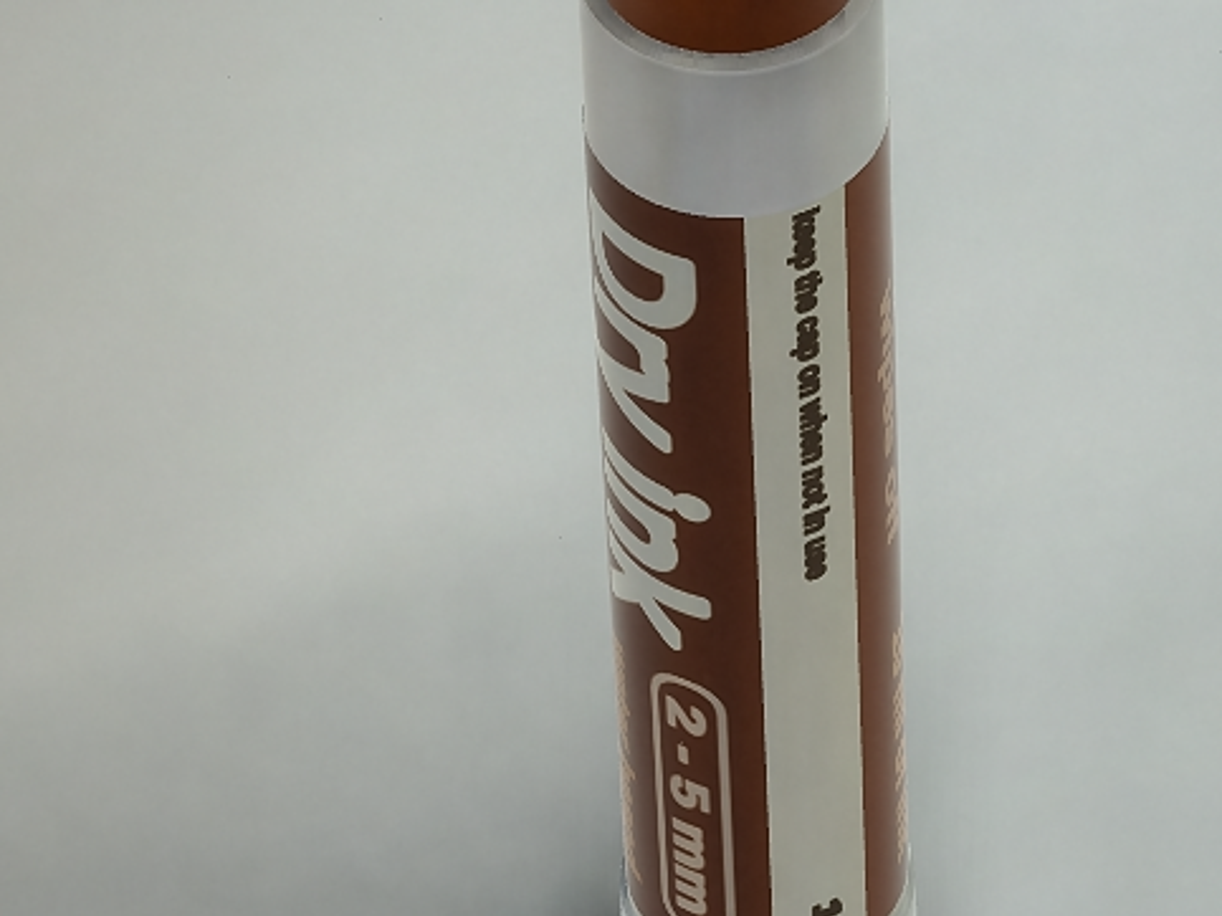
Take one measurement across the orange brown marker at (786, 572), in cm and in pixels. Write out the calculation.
Actual size ≈ 1.7 cm
Endpoints: (609, 580), (900, 567)
Apparent size = √((900 - 609)² + (580 - 567)²) = 291 px
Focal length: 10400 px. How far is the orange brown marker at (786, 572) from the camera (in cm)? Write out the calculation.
Depth = focal length · actual size / apparent size = 10400 · 1.7 / 291 = 60.8 cm
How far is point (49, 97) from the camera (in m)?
0.700
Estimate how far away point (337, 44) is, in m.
0.703
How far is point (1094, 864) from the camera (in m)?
0.653
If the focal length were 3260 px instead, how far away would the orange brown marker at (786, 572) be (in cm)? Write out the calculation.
Depth = focal length · actual size / apparent size = 3260 · 1.7 / 291 = 19.0 cm
